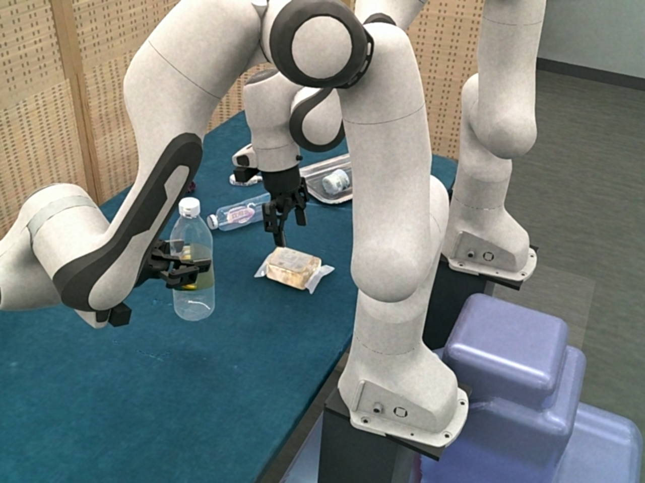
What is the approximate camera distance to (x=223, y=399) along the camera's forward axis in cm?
115.4

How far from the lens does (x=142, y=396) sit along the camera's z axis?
115.0 centimetres

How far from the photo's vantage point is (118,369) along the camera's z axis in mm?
1197

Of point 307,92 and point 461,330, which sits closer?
point 307,92

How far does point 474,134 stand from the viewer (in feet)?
4.607

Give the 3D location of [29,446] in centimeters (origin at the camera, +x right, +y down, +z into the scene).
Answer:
(-45.3, 31.7, 105.6)

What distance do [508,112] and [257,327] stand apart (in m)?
0.617

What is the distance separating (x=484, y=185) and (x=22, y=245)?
90.5 cm

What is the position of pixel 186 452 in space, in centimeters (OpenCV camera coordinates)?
(-21.2, 32.9, 106.3)

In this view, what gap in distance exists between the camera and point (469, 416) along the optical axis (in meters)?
1.279

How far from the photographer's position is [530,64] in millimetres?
1261

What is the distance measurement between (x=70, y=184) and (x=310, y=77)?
0.347 m

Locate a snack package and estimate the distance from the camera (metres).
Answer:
(304,264), 1.405 metres

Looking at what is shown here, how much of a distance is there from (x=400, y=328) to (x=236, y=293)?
460 millimetres

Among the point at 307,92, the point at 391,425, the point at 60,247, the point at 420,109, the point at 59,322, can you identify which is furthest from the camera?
the point at 59,322

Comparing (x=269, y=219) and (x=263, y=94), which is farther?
(x=269, y=219)

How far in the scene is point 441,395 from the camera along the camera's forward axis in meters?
1.093

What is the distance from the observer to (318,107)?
115.1 centimetres
